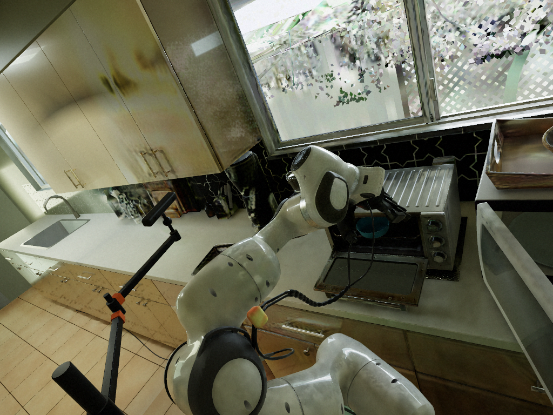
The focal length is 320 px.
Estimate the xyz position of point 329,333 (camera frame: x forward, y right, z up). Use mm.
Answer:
(1211, 201, -475)

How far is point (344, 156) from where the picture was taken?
148.8cm

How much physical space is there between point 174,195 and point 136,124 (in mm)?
605

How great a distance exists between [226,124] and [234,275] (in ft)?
3.586

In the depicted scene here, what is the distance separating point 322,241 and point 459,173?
62.7 cm

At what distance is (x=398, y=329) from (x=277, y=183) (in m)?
1.024

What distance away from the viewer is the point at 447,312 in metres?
0.940

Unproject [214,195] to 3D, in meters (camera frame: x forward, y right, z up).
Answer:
(2.151, -0.416, 0.082)

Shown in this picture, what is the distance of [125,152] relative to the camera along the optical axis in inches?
67.50

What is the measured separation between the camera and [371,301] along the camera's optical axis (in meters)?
1.040

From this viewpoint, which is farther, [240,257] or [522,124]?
[522,124]

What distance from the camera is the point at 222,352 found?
0.408 metres

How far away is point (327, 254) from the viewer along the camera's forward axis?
1371 millimetres

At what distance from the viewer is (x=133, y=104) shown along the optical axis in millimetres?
1453

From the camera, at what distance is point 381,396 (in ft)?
1.792

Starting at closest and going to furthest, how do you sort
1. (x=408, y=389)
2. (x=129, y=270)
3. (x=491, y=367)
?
1. (x=408, y=389)
2. (x=491, y=367)
3. (x=129, y=270)

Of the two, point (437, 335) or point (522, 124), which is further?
point (522, 124)
